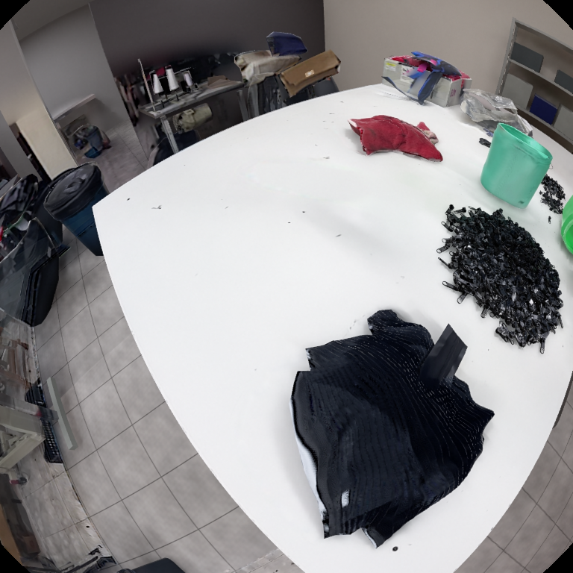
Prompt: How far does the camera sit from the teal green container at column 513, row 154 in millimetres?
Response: Estimated at 431 millimetres.

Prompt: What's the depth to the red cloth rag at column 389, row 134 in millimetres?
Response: That's 653 millimetres.

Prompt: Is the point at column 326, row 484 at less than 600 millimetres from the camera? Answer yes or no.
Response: yes

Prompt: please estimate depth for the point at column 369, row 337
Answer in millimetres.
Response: 359 millimetres or so.

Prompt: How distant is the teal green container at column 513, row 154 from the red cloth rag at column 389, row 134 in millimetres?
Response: Just about 364 millimetres.

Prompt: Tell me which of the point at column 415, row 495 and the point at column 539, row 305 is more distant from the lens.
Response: That would be the point at column 539, row 305.

